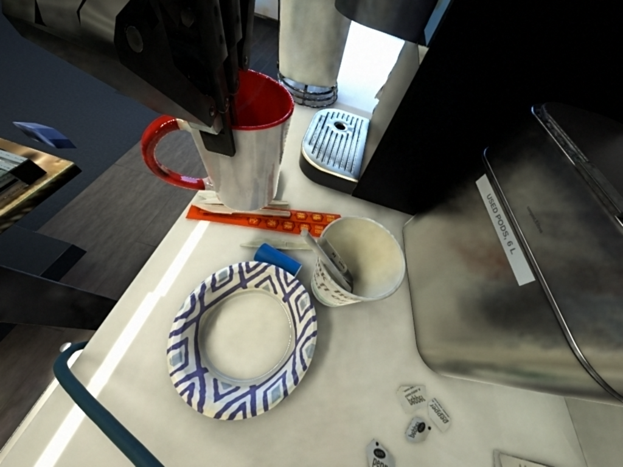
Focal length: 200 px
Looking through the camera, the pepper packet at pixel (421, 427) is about 9 inches away.
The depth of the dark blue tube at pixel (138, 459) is 5 inches.
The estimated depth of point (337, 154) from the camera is 15 inches.
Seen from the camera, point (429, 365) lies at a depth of 10 inches.
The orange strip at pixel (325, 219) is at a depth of 13 inches.
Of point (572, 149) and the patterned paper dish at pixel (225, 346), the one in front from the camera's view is point (572, 149).
